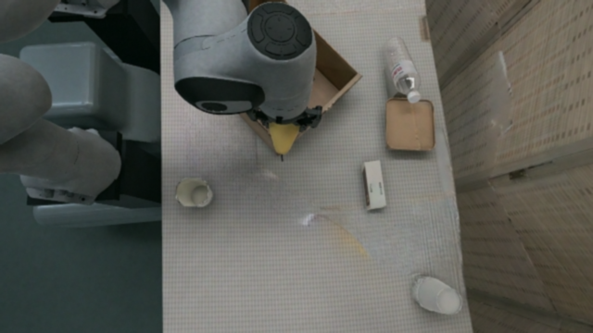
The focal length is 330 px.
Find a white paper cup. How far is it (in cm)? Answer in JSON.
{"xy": [197, 189], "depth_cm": 81.6}
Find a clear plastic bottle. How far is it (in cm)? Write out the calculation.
Position in the image: (409, 78)
Edge pixels: (390, 70), (412, 61)
Size in the image = √((412 − 390)² + (70 − 61)²) = 24 px
Physical size ≈ 5.7 cm
Depth = focal length × physical size / size in the image = 330 × 5.7 / 24 = 78.4 cm
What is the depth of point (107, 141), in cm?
81.8
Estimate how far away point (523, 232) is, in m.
0.87
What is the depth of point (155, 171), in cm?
102.3
